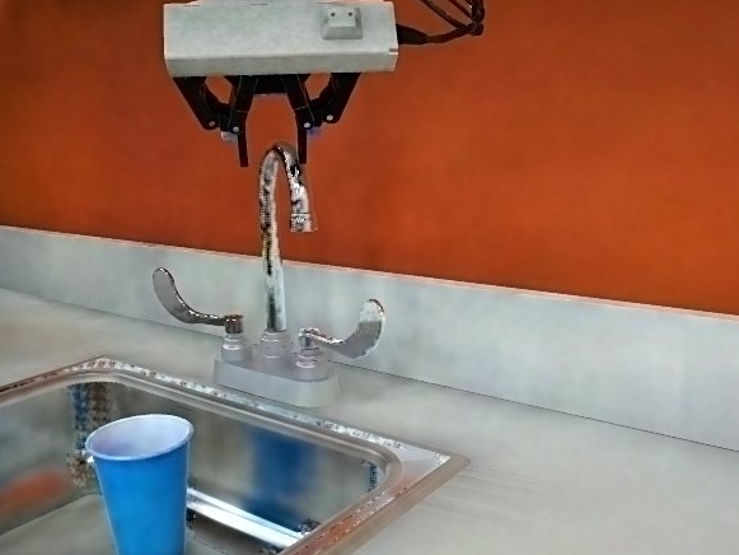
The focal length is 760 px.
- In three-dimensional space, how far apart are the faucet spout near <266, 177> and the blue cup near <146, 540>? Round it. Tell me briefly.
- Roughly 33 cm.
- Estimate the distance from the camera to the faucet handle near <373, 311>. Round it. Tell me briefly.
- 64 cm, roughly.
- How far away does the faucet spout near <266, 177> sit from the point where this was shot? Round it. Tell me briefly.
- It's 70 cm away.
- The spot at pixel <402, 120> and the blue cup near <146, 540>: which one is nearer to the camera? Tell me briefly.
- That would be the blue cup near <146, 540>.
- Tell me if the spot at pixel <313, 309> is nearer to the camera than 200 cm. True or false?
- True
